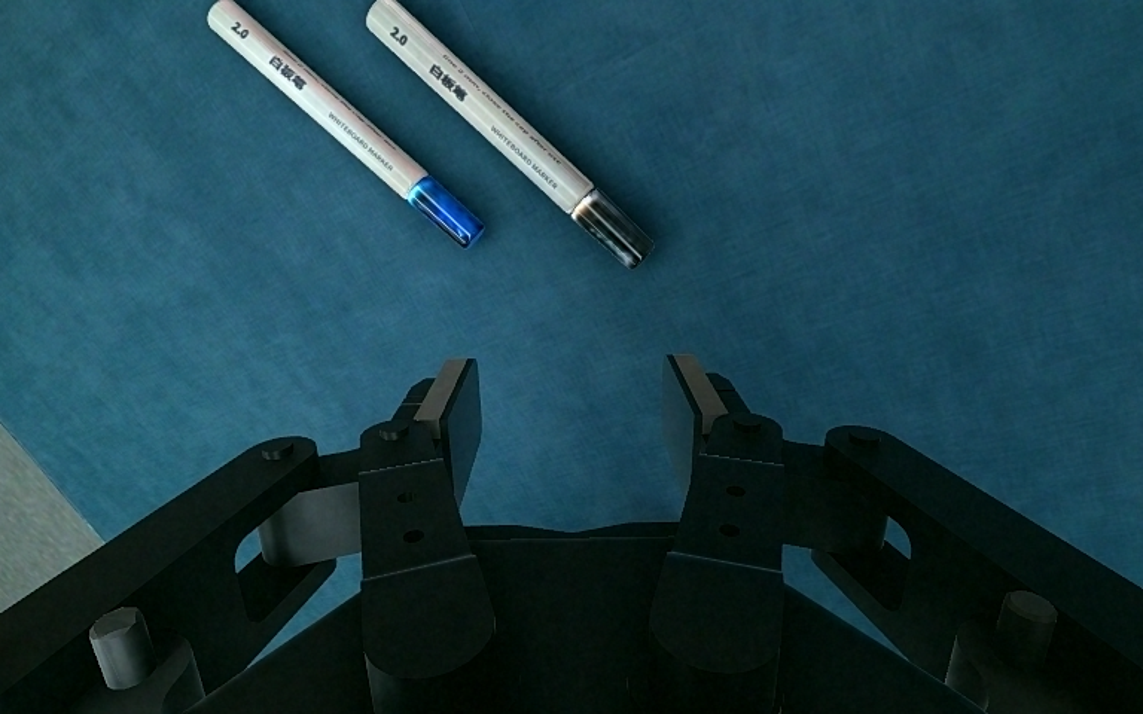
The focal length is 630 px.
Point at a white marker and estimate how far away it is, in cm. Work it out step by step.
Pixel: (405, 45)
Edge pixels: (372, 5), (580, 199)
Size in the image = sqrt((580 - 372)^2 + (199 - 5)^2) = 284 px
Real size ≈ 10.7 cm
Depth = focal length * real size / size in the image = 630 * 10.7 / 284 = 23.7 cm
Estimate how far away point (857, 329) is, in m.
0.256
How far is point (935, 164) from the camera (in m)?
0.223
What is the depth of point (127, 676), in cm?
7.1
